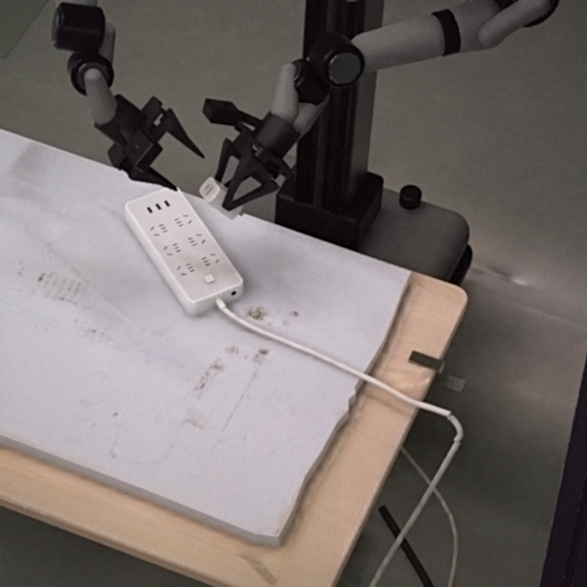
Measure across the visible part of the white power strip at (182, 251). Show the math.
Real span ≈ 9.1 cm
Edges: (157, 268), (210, 233)
Span in pixels = √((210 − 157)² + (268 − 233)²) = 64 px
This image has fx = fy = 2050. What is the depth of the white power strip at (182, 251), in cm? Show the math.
Distance from the camera = focal length × real span ÷ span in pixels = 2050 × 9.1 ÷ 64 = 291.5 cm
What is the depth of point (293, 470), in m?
2.725
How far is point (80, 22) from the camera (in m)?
2.673
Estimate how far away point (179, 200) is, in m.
2.988
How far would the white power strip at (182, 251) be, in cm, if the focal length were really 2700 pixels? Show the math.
Distance from the camera = focal length × real span ÷ span in pixels = 2700 × 9.1 ÷ 64 = 383.9 cm
